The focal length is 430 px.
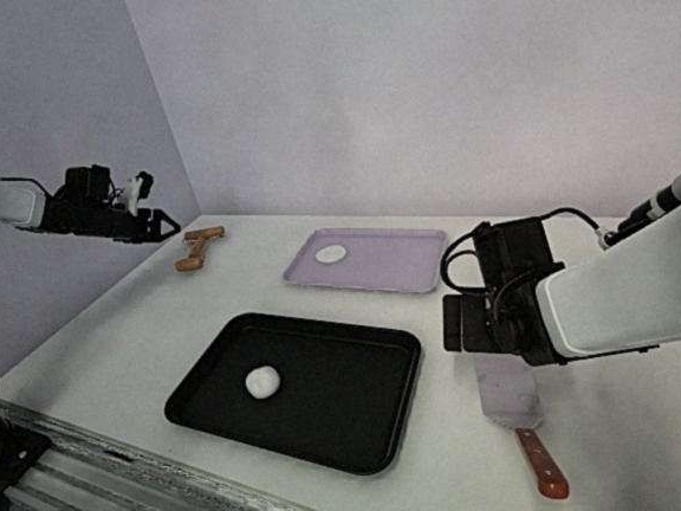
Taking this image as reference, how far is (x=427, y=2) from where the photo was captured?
32.29 inches

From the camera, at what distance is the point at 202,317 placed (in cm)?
82.0

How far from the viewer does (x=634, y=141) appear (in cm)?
85.3

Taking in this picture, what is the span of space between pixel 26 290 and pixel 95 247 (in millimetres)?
178

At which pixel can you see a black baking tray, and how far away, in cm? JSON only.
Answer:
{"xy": [339, 396], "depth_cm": 61.0}

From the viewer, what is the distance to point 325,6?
87.3cm

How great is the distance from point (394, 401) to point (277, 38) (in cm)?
79.2

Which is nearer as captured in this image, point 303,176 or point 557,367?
point 557,367

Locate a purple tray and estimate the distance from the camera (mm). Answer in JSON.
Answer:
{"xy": [383, 251], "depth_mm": 919}

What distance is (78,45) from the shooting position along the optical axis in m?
0.894

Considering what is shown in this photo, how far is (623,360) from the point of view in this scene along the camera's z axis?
603 mm

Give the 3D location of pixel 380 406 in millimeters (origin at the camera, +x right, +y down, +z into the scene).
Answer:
(51, 205, 587)

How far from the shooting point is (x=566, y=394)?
0.569 meters

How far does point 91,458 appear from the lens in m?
0.571

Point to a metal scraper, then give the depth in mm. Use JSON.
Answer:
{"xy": [497, 377], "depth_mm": 603}

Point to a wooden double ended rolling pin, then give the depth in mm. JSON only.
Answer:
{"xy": [196, 264], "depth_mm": 967}

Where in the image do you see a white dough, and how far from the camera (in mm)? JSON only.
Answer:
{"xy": [264, 382], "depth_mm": 622}

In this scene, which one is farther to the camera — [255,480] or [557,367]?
[557,367]

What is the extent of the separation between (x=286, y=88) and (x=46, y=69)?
0.510 m

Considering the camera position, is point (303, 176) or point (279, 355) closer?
point (279, 355)

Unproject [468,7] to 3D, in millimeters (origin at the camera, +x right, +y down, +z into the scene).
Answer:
(229, -451, 806)

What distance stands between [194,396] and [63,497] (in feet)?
0.671
